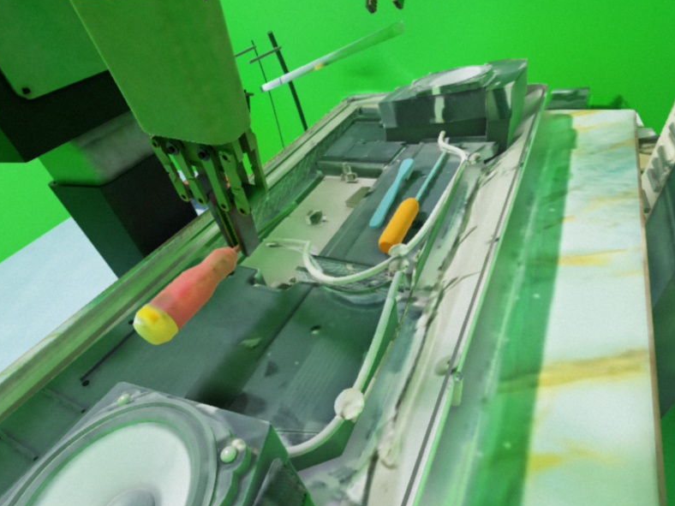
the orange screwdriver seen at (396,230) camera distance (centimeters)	40.8
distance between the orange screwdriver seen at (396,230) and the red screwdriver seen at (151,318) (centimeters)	25.6
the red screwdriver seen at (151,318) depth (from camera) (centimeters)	26.1
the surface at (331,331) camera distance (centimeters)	31.7
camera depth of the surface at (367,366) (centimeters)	26.2
